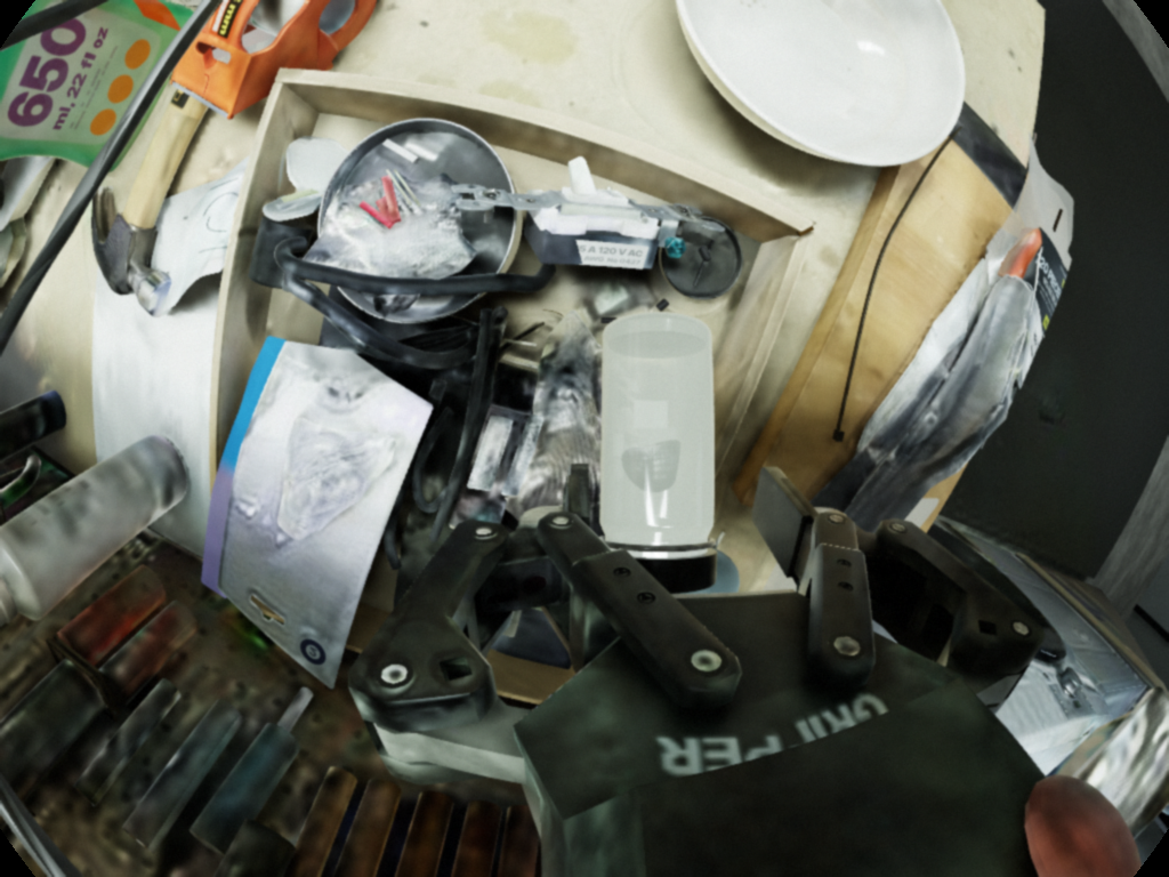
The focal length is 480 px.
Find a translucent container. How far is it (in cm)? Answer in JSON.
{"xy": [645, 488], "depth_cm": 17.2}
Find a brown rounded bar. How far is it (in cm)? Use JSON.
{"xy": [359, 857], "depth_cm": 13.8}
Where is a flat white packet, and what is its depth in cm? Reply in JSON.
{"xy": [288, 541], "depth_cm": 19.7}
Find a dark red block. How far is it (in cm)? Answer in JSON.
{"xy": [91, 636], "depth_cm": 14.6}
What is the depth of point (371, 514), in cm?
19.4
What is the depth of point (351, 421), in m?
0.188
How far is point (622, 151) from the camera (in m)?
0.159
